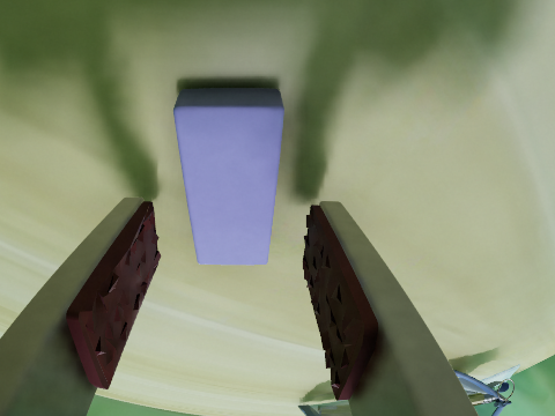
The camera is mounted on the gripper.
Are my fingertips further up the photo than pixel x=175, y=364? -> yes
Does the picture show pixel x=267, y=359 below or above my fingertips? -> below
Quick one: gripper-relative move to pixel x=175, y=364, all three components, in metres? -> left 0.043 m, down 0.147 m and forward 0.079 m
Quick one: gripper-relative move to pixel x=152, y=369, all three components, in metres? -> left 0.065 m, down 0.164 m and forward 0.086 m
